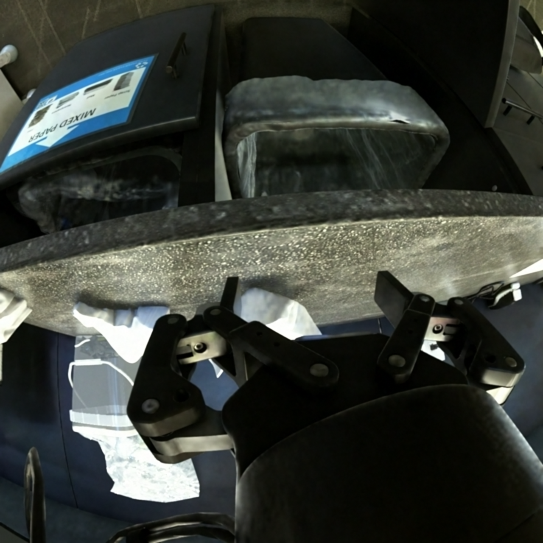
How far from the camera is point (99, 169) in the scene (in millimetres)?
597

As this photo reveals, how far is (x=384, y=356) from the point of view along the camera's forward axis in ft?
0.257

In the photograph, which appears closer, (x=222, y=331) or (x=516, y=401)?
(x=222, y=331)

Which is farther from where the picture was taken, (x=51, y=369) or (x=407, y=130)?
(x=51, y=369)

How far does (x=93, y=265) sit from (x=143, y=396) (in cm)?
20.8

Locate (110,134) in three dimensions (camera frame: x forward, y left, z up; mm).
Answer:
(277, 210, 178)

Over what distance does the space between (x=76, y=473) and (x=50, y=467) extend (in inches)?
5.81

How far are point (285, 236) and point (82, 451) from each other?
3.360 feet

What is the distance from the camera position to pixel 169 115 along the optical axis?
0.285 meters

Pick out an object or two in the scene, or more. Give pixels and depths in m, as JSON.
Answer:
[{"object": "bin cabinet", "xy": [119, 74], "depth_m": 0.335}, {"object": "crumpled white paper", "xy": [137, 325], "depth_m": 0.330}]

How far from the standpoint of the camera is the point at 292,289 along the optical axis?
37.5 cm

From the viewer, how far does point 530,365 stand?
2.358ft

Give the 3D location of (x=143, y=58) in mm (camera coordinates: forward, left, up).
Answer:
(353, 237, 395)

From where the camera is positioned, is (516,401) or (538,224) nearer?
(538,224)

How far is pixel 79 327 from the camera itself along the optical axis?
482 mm

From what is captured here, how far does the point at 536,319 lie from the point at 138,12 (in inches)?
75.28

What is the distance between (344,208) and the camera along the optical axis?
217 mm

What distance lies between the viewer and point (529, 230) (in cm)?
26.4
